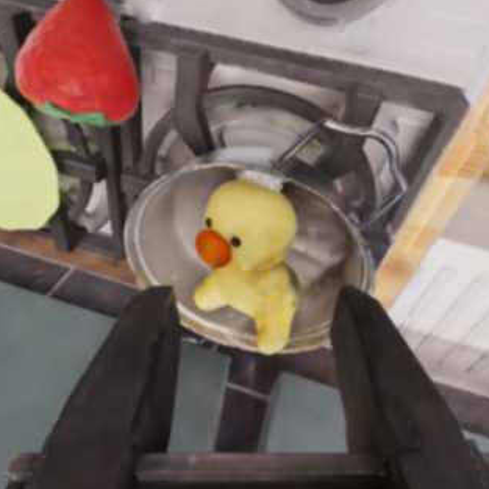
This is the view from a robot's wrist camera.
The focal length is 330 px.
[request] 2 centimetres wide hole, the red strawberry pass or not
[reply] No
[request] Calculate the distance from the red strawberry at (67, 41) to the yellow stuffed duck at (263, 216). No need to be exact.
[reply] Straight-line distance, the red strawberry at (67, 41) to the yellow stuffed duck at (263, 216): 8 centimetres.
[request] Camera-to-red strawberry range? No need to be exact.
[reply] Looking through the camera, the red strawberry is about 10 centimetres away.
